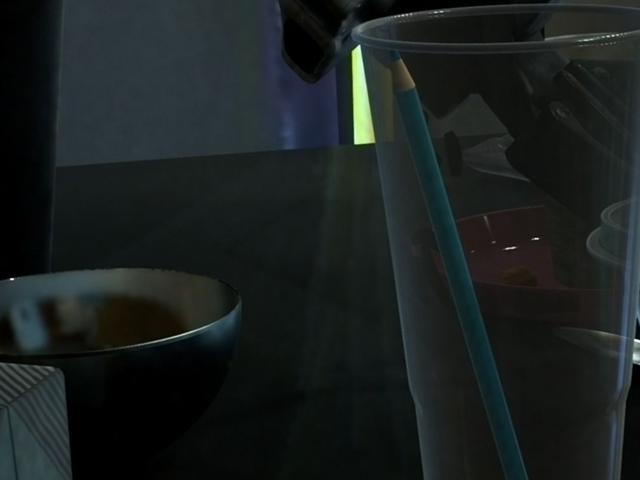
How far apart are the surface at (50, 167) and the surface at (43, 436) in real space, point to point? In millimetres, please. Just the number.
623

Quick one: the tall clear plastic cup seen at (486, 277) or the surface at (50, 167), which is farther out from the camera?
surface at (50, 167)

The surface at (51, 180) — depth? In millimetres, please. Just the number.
1033

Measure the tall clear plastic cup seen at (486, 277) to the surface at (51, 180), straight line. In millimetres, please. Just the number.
481

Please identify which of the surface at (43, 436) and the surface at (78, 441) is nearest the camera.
surface at (43, 436)

